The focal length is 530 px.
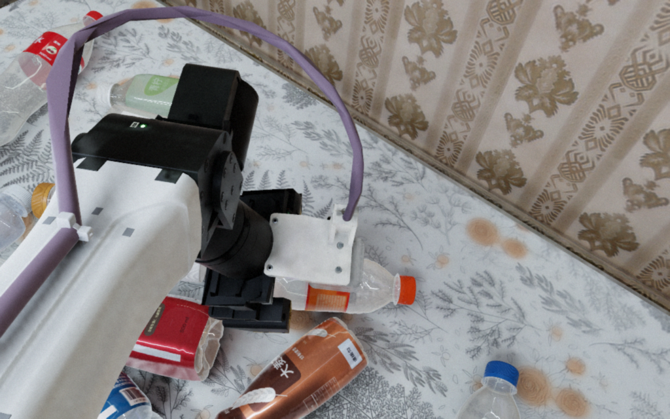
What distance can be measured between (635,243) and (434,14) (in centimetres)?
34.0

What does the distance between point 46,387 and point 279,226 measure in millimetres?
273

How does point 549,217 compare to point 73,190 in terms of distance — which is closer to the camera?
point 73,190

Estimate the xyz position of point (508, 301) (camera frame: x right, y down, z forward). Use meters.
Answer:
(0.188, 0.100, 0.576)

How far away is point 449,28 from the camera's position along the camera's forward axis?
0.575 metres

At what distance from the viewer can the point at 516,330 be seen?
557 millimetres

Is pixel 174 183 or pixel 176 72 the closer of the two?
pixel 174 183

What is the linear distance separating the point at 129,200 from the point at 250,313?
0.741ft

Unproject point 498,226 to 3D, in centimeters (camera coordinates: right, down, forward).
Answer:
(19.5, 2.0, 63.3)

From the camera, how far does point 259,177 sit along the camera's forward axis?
0.648m

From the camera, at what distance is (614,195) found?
0.574 metres

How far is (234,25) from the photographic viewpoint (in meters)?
0.338

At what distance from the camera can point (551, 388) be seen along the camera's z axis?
1.718 ft

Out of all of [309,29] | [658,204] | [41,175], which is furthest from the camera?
[309,29]

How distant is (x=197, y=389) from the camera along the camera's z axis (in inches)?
19.58

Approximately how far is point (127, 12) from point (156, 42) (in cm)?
50.9

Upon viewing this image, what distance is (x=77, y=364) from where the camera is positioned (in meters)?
0.178

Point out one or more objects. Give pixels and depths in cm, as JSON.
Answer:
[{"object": "brown plastic bottle", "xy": [328, 372], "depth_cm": 46.0}]
